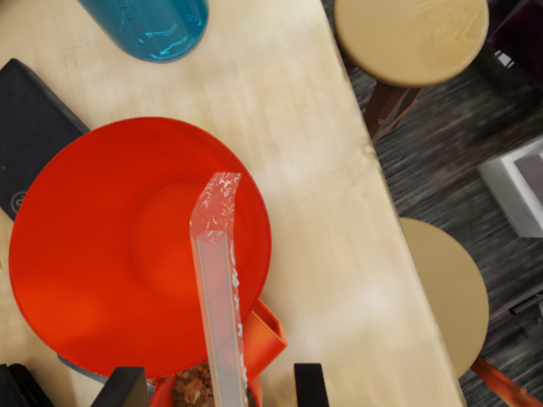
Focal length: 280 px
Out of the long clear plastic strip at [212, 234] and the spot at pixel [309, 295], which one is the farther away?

the spot at pixel [309, 295]

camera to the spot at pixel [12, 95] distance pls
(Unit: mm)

227 mm

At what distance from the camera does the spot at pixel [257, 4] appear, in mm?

254 mm

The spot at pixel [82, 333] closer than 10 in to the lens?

yes

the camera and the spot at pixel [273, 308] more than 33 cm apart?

no

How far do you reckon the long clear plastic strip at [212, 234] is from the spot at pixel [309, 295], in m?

0.14 m

